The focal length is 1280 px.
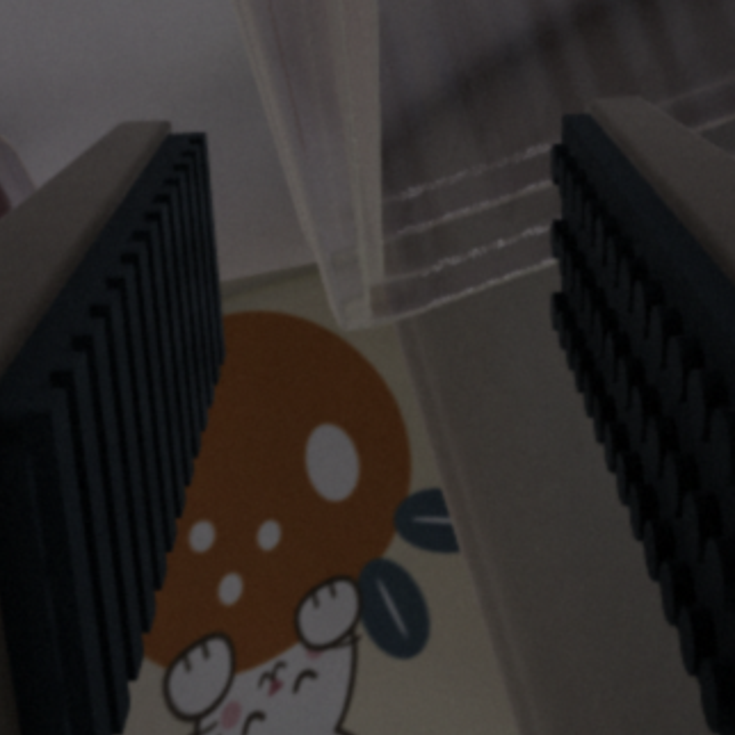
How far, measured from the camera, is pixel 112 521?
6.2cm

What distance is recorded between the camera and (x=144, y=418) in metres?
0.070

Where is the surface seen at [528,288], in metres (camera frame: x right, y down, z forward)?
(0.038, -0.019, 0.304)

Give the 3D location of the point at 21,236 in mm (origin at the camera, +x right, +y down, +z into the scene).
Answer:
(-20, -7, 71)

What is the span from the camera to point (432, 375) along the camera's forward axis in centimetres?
34.2

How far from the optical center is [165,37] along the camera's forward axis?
0.737 feet

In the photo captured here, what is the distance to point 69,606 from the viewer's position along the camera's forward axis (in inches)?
2.12

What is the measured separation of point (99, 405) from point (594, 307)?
37 millimetres

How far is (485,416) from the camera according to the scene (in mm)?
323

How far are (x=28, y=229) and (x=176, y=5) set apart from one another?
0.497ft

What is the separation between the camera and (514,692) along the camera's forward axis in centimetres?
34.5

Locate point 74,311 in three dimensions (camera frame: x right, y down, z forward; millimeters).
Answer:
(-14, -3, 61)

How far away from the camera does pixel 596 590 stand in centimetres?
30.0

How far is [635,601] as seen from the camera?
0.293 metres
